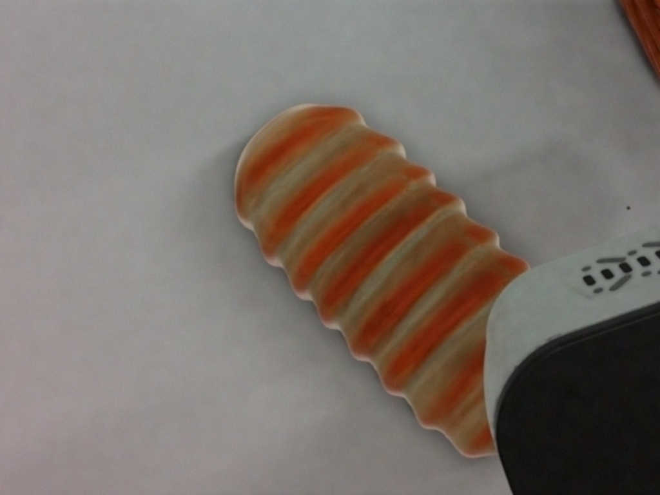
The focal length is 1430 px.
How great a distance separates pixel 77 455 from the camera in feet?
1.71

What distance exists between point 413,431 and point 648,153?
132 millimetres

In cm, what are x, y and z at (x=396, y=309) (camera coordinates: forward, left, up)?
(47.5, -2.2, -2.1)

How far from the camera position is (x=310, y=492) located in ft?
1.66

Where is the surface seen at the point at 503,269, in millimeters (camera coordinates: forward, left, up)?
(477, -58, -7)

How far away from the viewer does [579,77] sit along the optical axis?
53.2cm

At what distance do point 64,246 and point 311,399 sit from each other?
0.11 meters

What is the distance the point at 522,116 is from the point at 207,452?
0.552 feet

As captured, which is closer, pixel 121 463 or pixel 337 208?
pixel 337 208

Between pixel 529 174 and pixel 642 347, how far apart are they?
324mm

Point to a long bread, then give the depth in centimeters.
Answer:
(382, 295), 47.8 centimeters

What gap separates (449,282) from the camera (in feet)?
1.56

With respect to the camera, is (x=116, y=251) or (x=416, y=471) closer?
(x=416, y=471)

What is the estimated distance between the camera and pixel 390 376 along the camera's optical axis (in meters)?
0.48

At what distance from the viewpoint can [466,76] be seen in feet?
1.76

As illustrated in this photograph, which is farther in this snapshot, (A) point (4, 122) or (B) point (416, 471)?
(A) point (4, 122)

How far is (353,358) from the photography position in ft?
1.70

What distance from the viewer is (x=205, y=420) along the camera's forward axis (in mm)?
518
